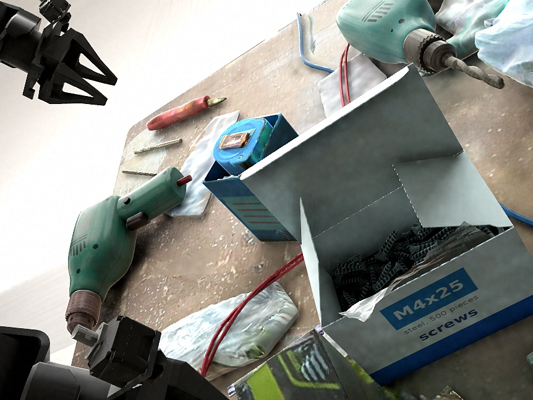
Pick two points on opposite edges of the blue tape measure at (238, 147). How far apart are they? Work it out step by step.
Physical size ≈ 5.5 cm
Opposite edges: (221, 165), (267, 120)
Size in pixels = √((267 - 221)² + (165 - 120)²) = 64 px
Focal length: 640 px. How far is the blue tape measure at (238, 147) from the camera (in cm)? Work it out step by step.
Distance from the camera = focal length · physical size / size in pixels = 640 · 5.5 / 64 = 55.0 cm
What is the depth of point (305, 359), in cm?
43.6
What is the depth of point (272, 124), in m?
0.583
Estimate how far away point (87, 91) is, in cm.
85.9
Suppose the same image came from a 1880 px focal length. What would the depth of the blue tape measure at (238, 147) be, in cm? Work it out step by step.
Distance from the camera = focal length · physical size / size in pixels = 1880 · 5.5 / 64 = 161.6 cm
